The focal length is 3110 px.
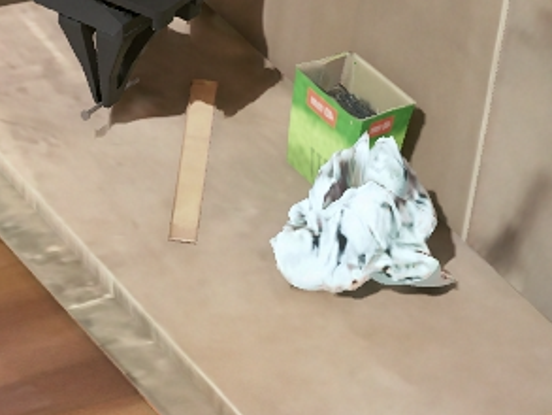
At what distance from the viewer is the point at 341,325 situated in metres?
1.93

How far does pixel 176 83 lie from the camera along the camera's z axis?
2.15 meters

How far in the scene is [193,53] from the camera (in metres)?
2.19

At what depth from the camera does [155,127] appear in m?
2.10

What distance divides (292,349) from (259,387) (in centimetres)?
4.7

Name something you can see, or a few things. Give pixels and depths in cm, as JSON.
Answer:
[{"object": "crumpled paper", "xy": [383, 204], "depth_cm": 194.4}, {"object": "light wooden strip", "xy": [193, 204], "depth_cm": 202.2}]

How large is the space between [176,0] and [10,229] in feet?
0.59

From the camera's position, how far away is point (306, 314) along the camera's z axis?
193.6 centimetres

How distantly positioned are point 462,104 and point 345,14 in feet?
0.45

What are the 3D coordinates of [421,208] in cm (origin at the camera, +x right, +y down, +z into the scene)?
(9.3, 0.1, 198.6)

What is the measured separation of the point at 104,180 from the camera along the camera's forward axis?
203.8 cm

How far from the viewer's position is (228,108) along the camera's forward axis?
7.000 ft

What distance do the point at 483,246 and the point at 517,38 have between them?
0.16 metres

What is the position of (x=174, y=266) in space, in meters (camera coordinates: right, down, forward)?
(-0.064, 0.037, 1.962)

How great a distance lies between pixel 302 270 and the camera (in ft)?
6.40
